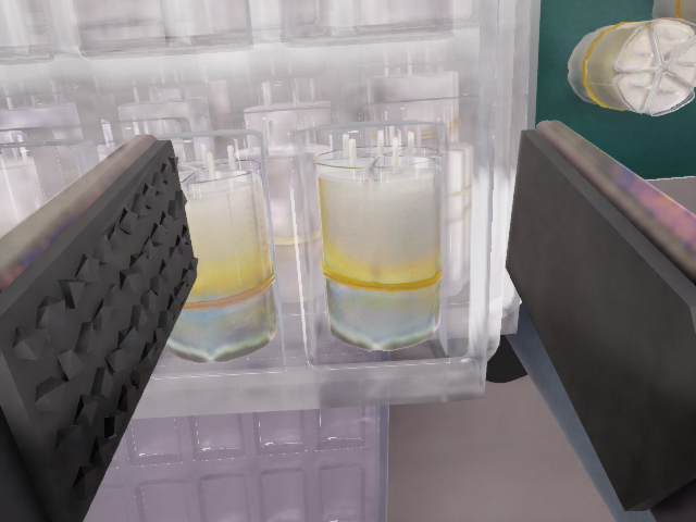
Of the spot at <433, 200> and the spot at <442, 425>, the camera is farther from the spot at <442, 425>.
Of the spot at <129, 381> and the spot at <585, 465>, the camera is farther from the spot at <585, 465>.
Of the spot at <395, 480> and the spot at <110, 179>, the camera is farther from the spot at <395, 480>.
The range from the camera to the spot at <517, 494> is 1310 millimeters.
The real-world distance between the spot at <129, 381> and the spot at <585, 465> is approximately 643 millimeters.
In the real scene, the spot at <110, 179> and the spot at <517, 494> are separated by 1426 millimeters, point to point.
